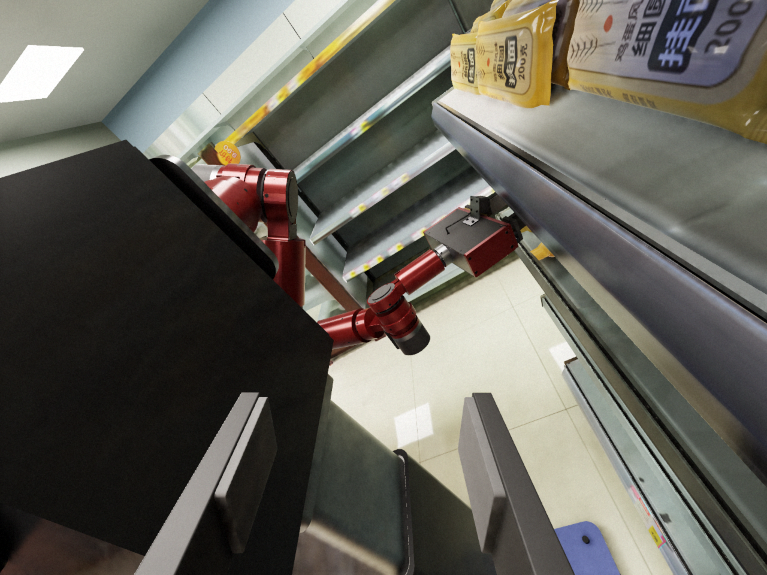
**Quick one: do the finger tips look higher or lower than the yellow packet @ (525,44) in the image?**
lower

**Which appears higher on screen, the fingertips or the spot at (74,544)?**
the fingertips

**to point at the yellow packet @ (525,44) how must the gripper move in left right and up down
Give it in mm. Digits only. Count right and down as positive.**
[142, -171]

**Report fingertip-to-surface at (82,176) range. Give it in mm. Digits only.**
309

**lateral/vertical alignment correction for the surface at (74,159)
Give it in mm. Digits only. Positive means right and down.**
[-242, -76]

